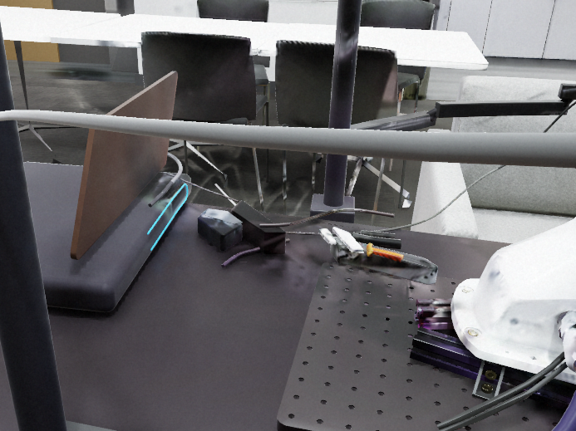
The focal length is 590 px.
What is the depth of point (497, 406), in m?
0.49
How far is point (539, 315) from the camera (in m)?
0.53
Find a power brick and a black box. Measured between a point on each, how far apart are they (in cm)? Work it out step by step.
Power brick: at (228, 227), depth ≈ 83.6 cm
Black box: at (261, 236), depth ≈ 81.6 cm
Offset in the image plane ≈ 4.8 cm
Depth offset = 83.6 - 81.6 = 2.0 cm
Straight-line distance = sqrt(offset in the image plane^2 + depth offset^2) = sqrt(4.8^2 + 2.0^2) = 5.2 cm
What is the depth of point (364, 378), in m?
0.58
